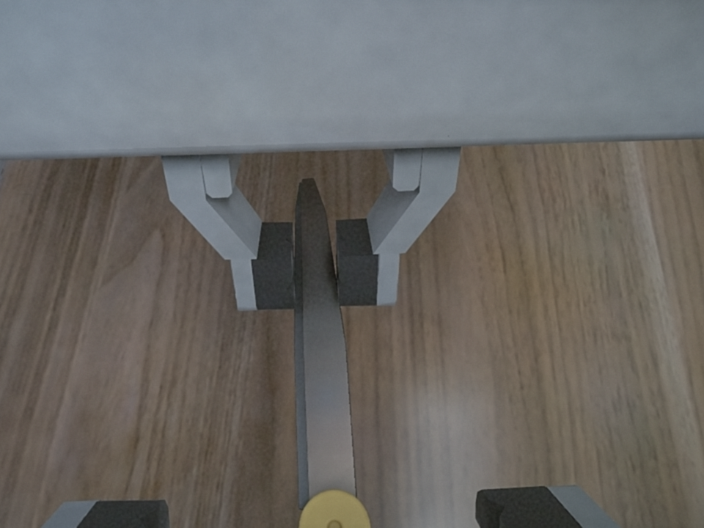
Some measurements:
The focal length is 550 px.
(1) How long would a straight line from the spot at pixel [608, 331] to the spot at pixel [556, 15] be in centimeters?
Solution: 20.9
(2) Measure how far the spot at pixel [298, 204] and the spot at pixel [250, 323] are from each other. (in centimeters)
Solution: 12.1
(3) Next, the distance between the spot at pixel [424, 369] and the spot at pixel [553, 426]. (in centimeters)
Solution: 6.0
(4) How far back from the lens is the spot at pixel [424, 369] in centimeters?
Solution: 25.6
